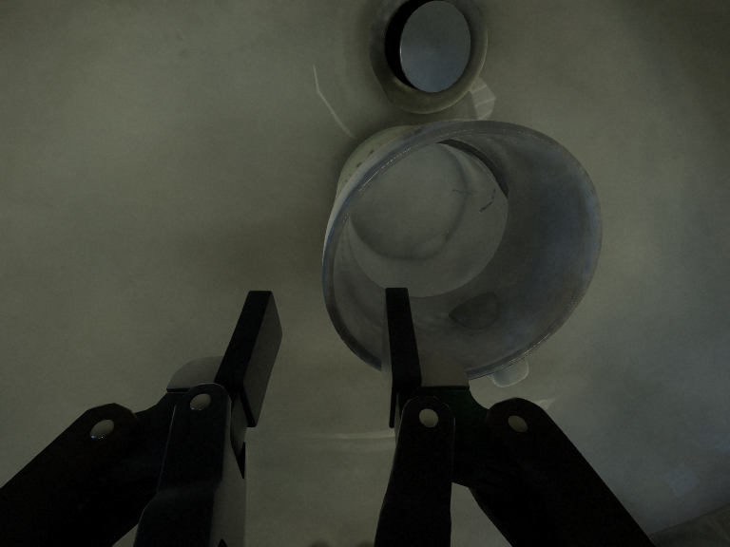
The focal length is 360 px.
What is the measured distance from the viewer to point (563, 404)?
10.25 inches

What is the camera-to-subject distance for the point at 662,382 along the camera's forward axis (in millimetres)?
231

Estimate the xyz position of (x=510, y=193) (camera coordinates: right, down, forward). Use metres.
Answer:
(0.061, -0.034, 0.154)

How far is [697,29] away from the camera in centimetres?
15.1

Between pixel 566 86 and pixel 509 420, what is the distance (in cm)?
18.4

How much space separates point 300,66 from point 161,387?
20.0cm

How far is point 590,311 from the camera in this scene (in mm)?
245

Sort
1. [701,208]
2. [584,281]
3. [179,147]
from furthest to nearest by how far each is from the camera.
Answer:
[701,208] → [179,147] → [584,281]

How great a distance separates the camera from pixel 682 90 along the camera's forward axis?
176mm

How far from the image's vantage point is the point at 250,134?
0.606 ft

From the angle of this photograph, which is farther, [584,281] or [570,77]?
[570,77]

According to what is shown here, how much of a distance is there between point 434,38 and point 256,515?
0.30m

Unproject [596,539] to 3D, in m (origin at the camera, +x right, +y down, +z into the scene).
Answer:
(0.038, 0.044, 0.060)

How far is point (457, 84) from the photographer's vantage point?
0.620ft

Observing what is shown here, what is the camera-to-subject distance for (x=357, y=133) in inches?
7.63

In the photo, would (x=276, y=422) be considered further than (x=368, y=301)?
Yes

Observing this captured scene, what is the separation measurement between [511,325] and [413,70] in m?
0.13
